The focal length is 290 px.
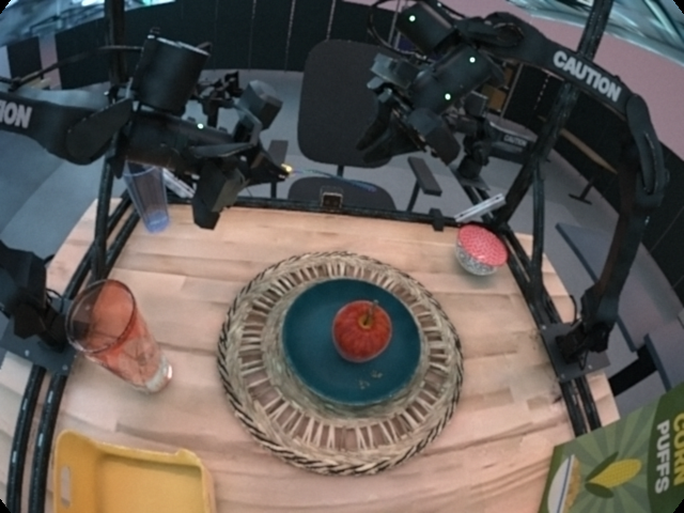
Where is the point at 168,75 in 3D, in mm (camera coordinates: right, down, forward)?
(-152, -158, 185)

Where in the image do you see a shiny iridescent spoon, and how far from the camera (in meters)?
(341, 179), 0.394 meters

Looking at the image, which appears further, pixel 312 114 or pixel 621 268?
pixel 312 114

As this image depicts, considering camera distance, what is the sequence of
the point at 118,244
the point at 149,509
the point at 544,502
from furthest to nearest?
the point at 118,244 > the point at 544,502 > the point at 149,509

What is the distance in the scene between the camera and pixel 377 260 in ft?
1.774

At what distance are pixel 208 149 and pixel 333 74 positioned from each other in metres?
1.046

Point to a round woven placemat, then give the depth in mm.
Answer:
[360, 419], 335 mm

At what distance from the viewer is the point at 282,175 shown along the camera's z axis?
0.361 metres

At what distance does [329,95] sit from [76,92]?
3.455ft

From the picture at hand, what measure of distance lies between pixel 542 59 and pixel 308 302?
0.456 metres

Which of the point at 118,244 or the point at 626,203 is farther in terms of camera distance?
the point at 118,244

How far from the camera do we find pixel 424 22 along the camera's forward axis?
252mm

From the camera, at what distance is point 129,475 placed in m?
0.215

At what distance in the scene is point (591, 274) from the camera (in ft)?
2.622

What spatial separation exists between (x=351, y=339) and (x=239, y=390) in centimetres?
16.2

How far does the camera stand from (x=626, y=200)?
24.9cm

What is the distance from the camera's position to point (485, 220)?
0.715m

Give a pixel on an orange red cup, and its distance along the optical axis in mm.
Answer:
[104,316], 253 mm

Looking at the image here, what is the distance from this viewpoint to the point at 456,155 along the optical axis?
27.8 cm

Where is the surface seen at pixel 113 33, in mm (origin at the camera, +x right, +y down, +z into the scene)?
(-375, -366, 264)

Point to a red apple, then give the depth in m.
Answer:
[357, 341], 0.327 m
